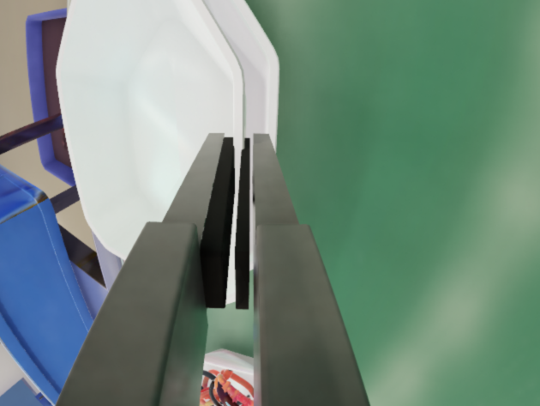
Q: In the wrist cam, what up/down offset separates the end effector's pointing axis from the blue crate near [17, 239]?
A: Roughly 11.8 cm down.
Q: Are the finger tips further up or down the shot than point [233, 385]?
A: In the shot, the finger tips appear further up.
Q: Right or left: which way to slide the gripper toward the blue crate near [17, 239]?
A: That's left.
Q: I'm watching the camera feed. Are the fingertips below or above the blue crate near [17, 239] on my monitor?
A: The fingertips appear above the blue crate near [17, 239] in the camera image.
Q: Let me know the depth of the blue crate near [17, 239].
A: Looks like 23.0 cm.
